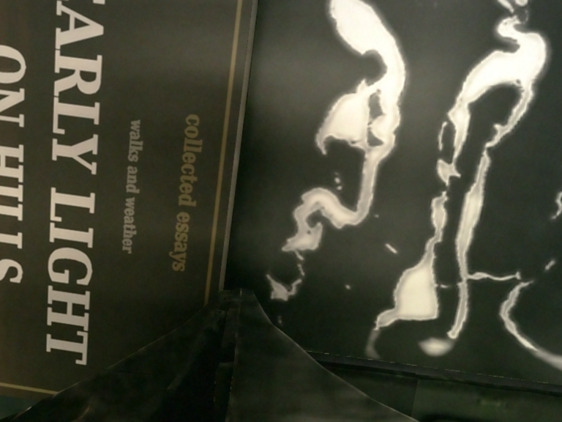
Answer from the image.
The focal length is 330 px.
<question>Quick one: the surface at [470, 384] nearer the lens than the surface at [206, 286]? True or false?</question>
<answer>False.</answer>
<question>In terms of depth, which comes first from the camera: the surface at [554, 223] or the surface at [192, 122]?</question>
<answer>Pretty sure it's the surface at [192, 122].</answer>
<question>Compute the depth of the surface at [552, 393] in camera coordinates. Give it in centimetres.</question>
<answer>Around 12.6 centimetres.</answer>
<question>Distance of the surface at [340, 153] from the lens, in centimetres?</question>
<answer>Estimated at 10.6 centimetres.</answer>
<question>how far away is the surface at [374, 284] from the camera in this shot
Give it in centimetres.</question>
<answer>Around 11.3 centimetres.</answer>
